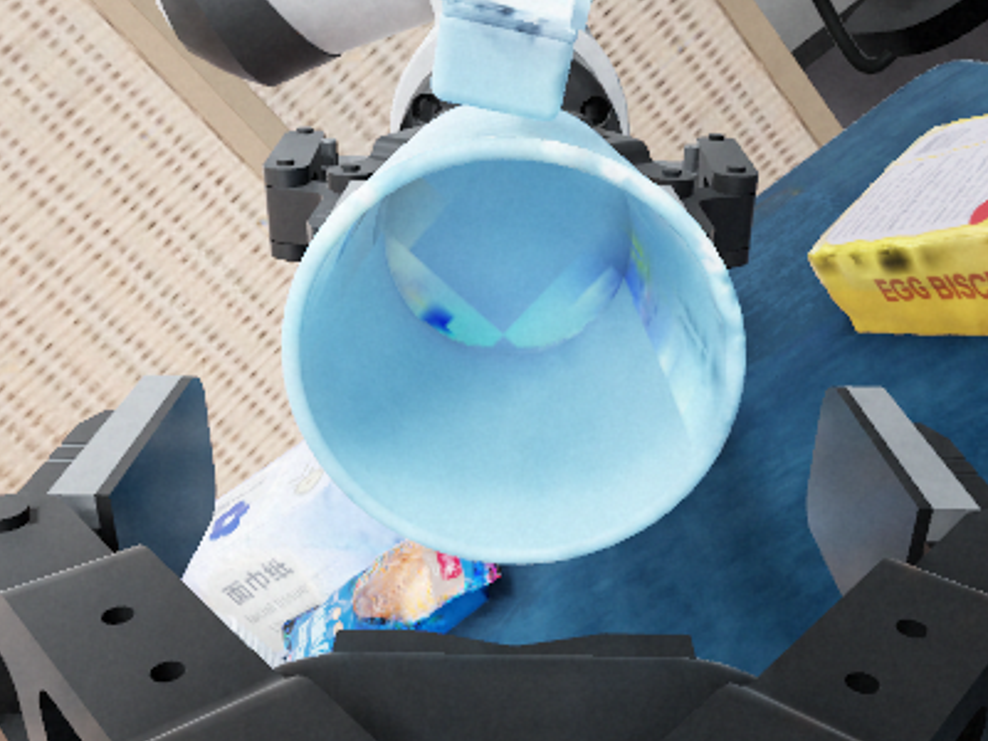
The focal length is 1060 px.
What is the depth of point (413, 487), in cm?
20.1
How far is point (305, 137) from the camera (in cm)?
31.5
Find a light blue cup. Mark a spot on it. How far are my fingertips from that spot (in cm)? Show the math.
Where the fingertips would meet: pixel (512, 426), depth ≈ 15.5 cm
Light blue cup: pixel (495, 344), depth ≈ 27.6 cm
Forward = object depth - fingertip depth = 27.6 - 15.5 = 12.1 cm
Right of the fingertips ≈ -0.4 cm
Down from the fingertips ≈ -2.8 cm
Distance = √(forward² + right² + down²) = √(12.1² + (-0.4)² + (-2.8)²) = 12.4 cm
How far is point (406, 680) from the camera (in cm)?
8.5
